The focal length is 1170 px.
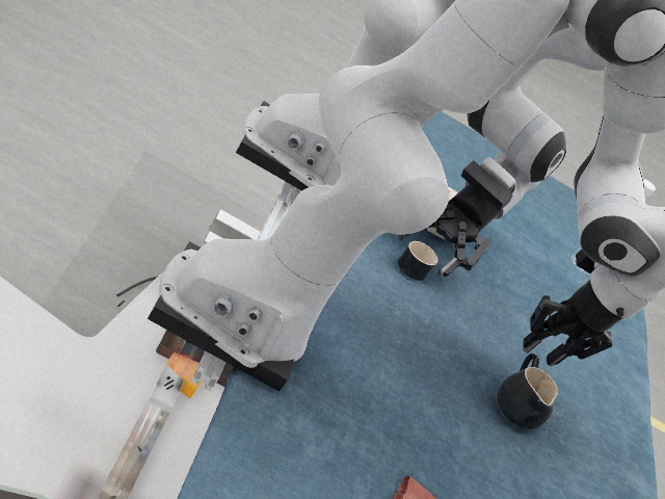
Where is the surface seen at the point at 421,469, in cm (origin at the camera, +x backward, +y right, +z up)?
(-160.8, 12.2, -30.2)

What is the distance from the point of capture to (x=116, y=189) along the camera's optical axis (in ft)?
9.88

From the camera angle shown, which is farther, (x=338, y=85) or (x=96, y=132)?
(x=96, y=132)

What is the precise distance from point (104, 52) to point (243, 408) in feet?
7.17

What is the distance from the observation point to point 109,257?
2.80 meters

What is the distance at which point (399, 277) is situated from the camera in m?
1.94

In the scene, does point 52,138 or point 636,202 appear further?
point 52,138

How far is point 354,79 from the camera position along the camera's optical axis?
1452 mm

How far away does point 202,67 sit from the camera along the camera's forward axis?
146.09 inches

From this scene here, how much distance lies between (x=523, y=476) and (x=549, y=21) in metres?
0.71

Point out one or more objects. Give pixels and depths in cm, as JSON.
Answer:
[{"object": "black pitcher", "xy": [521, 390], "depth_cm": 177.3}, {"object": "small black cup", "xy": [419, 264], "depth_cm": 193.6}]

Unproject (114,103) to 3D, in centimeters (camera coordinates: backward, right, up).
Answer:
(-330.3, -61.5, 41.3)

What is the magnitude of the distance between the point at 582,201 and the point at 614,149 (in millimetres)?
85

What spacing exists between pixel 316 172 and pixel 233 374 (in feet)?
1.74

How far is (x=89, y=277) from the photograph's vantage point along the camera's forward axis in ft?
8.90

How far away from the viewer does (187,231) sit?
9.952 ft

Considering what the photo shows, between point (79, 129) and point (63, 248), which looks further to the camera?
point (79, 129)

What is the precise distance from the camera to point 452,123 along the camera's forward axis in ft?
8.19
